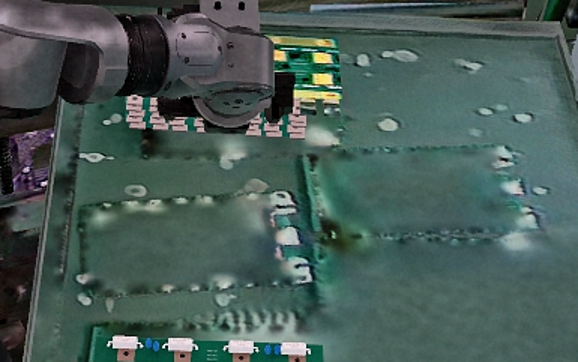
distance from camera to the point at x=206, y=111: 95.2 cm.
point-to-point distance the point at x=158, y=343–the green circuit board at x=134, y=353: 2.1 cm.
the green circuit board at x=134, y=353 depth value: 93.7 cm.
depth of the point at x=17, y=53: 73.2 cm.
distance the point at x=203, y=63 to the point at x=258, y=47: 5.7 cm.
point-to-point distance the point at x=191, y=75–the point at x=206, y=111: 12.1 cm.
